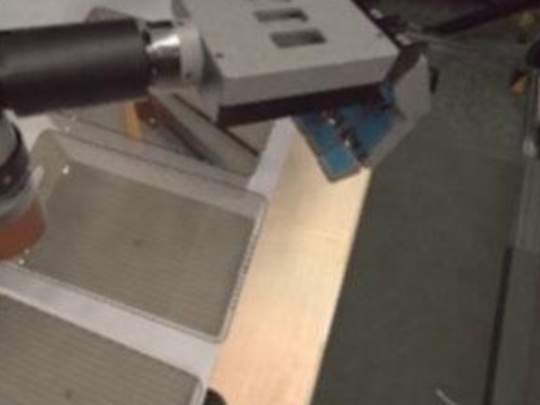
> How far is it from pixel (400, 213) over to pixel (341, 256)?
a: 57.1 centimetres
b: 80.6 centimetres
b
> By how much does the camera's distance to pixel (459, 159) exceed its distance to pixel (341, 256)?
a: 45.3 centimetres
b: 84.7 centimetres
b
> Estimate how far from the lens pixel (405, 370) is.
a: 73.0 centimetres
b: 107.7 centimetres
b
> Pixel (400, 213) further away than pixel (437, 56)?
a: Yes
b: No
b
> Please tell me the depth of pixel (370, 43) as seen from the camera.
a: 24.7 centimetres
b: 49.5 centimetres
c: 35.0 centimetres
a
